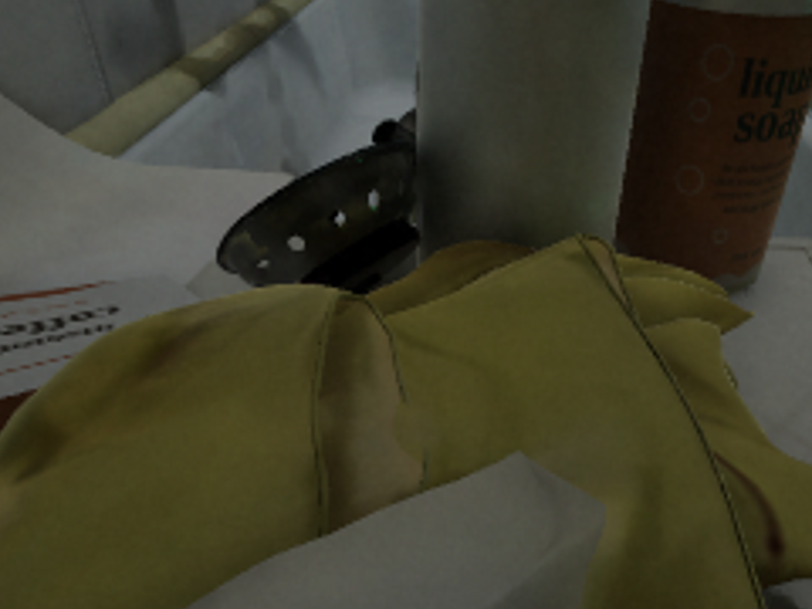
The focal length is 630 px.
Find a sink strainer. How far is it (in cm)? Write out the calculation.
Pixel: (380, 238)
Opposite edges: (240, 280), (415, 193)
Apparent size = √((415 − 240)² + (280 − 193)²) = 195 px
Physical size ≈ 6.5 cm
Depth = focal length × physical size ÷ apparent size = 630 × 6.5 ÷ 195 = 21.0 cm
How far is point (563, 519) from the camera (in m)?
0.111
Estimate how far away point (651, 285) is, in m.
0.177
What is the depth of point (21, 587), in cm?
10.2
